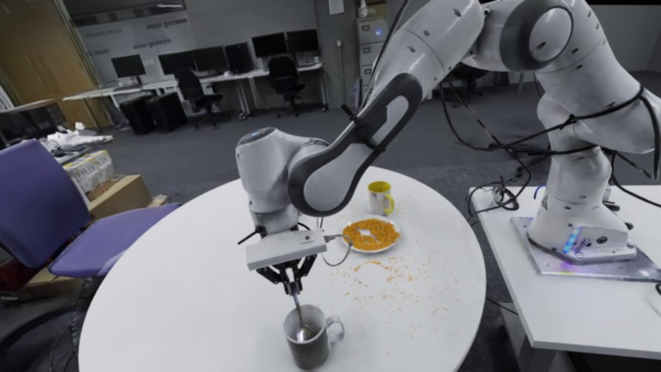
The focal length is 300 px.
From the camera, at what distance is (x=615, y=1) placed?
3.034 ft

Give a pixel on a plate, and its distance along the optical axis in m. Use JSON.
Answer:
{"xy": [395, 225], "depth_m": 0.976}

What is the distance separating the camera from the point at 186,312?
0.792 metres

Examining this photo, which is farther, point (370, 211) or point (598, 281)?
point (370, 211)

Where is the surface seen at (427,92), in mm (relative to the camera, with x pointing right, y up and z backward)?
(152, 147, -464)

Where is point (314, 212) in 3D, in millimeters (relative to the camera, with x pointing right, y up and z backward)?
(-24, -40, -440)

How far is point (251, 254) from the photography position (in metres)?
0.486

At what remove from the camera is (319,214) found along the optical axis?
44.6 centimetres

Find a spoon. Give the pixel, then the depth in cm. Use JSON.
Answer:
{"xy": [305, 332], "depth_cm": 62.3}

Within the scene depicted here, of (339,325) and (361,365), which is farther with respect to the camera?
(339,325)

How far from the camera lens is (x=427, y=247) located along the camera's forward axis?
898 mm

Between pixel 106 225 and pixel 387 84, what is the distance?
176.3 centimetres

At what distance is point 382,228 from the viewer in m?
0.980

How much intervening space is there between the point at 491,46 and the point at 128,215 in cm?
185.8

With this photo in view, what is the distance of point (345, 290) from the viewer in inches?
31.14

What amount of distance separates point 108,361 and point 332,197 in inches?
27.87

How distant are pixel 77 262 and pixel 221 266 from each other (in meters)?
0.894

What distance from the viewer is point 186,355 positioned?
2.245ft

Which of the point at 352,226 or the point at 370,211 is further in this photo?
the point at 370,211

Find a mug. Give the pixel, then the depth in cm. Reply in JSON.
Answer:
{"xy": [381, 196], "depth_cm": 101.9}
